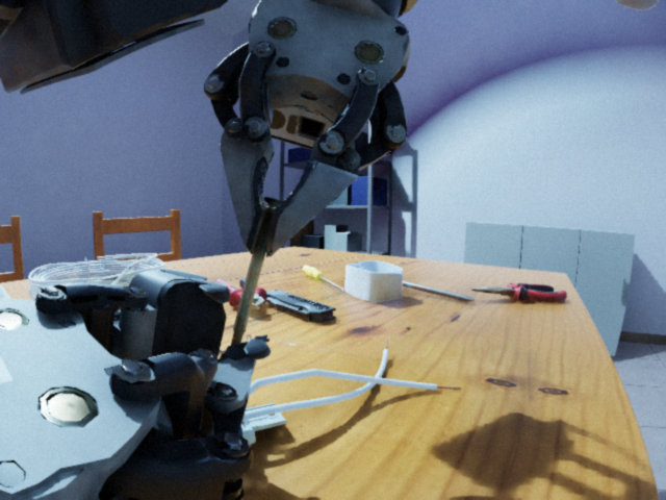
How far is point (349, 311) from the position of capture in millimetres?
395

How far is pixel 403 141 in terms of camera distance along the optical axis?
129 millimetres

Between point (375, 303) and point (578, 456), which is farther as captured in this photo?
point (375, 303)

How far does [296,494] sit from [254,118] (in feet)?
0.530

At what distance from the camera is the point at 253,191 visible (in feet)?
0.405

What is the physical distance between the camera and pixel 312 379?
0.225m

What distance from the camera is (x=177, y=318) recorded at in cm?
11.2

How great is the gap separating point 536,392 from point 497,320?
17.3 cm

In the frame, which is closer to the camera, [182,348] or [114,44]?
[114,44]

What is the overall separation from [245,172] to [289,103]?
0.049 metres

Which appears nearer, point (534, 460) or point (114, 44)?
point (114, 44)

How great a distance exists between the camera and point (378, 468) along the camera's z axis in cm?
13.2

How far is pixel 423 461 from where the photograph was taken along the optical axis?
0.134m

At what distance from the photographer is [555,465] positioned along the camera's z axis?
11.1 cm

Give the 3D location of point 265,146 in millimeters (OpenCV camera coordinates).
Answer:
(-27, -41, 121)

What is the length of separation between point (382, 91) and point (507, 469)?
0.192 m

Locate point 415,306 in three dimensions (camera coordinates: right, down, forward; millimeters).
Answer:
(111, 76, 417)
